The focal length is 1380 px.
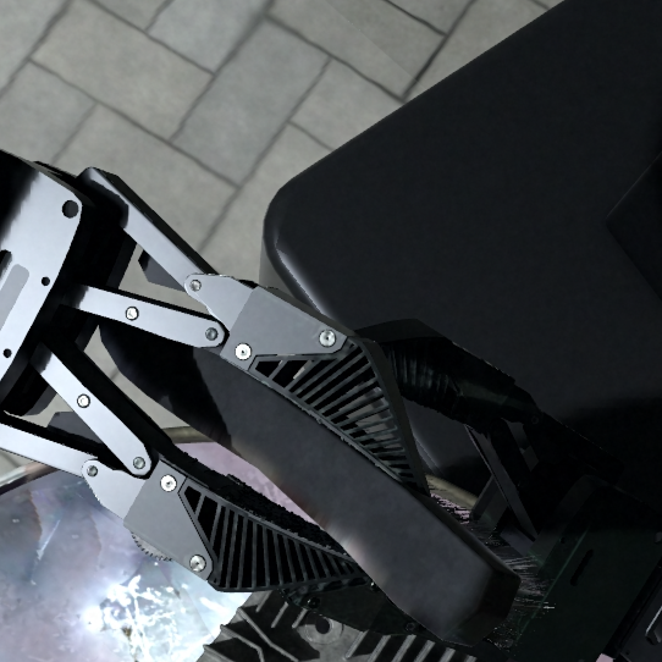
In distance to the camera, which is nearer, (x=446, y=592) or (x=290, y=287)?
(x=446, y=592)

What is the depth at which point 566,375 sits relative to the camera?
1.380m

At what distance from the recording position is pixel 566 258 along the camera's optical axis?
4.621ft

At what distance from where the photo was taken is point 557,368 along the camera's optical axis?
1.381 metres

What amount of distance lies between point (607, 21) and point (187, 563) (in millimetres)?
1175

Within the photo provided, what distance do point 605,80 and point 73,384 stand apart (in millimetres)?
1130

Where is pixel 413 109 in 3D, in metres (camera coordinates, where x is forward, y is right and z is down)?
(1.435, 0.084, -0.225)

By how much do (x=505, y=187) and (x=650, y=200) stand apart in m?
0.171

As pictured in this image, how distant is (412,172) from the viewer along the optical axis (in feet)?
4.652

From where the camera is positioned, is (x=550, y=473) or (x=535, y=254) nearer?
(x=550, y=473)

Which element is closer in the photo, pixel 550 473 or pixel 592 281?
pixel 550 473

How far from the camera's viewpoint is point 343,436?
406 mm

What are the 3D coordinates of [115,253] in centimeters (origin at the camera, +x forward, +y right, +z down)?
(44.8, -7.0, -2.5)

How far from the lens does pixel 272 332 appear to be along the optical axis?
40.9 centimetres

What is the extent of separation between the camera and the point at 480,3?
71.73 inches

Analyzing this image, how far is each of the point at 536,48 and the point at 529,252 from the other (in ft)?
0.716

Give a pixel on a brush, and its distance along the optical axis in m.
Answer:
[417,551], 0.388 m

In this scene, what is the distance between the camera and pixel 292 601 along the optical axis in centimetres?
51.5
